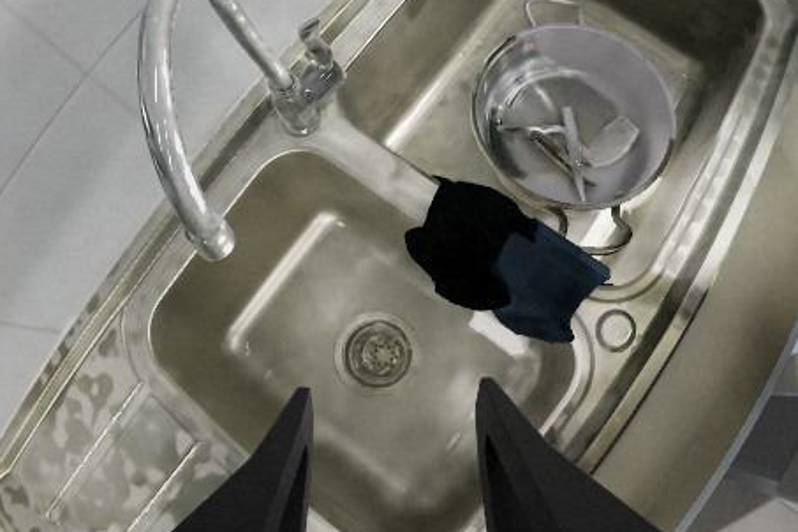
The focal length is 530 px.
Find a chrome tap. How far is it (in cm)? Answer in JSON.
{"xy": [284, 103], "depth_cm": 50.7}
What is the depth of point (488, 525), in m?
0.11
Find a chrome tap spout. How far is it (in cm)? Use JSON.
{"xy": [157, 125], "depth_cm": 24.2}
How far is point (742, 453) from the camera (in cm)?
53.8
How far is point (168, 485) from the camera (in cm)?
46.2
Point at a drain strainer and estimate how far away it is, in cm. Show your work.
Pixel: (384, 362)
Edge pixels: (343, 354), (412, 354)
Size in pixels = 412 − 343 = 69 px
Physical size ≈ 8.8 cm
Distance = focal length × physical size ÷ size in pixels = 530 × 8.8 ÷ 69 = 67.6 cm
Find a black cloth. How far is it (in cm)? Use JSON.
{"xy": [458, 214], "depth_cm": 47.6}
